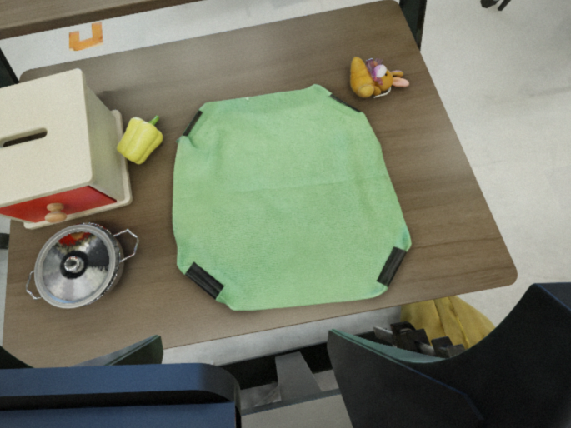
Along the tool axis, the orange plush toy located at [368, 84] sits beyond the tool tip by 36 centimetres.
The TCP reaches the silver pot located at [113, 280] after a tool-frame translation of 15 centimetres to the left, 15 centimetres down and 21 centimetres forward.
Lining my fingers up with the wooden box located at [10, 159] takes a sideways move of 25 centimetres to the left.
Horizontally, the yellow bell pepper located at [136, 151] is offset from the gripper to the left.
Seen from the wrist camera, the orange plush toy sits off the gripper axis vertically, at 5 centimetres up.
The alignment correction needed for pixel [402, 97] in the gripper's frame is 24 centimetres to the right and 3 centimetres up.
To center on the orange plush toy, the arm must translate right.
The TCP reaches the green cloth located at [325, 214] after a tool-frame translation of 11 centimetres to the right, 10 centimetres down and 26 centimetres forward.
